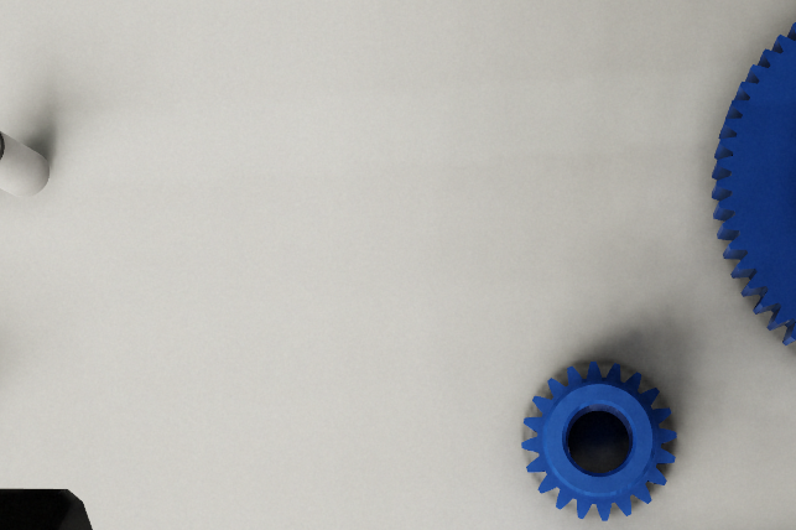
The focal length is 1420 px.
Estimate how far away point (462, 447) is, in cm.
21.5
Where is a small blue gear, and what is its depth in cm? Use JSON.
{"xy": [601, 390], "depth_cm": 19.6}
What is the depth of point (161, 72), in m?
0.232
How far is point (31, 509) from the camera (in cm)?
4.9
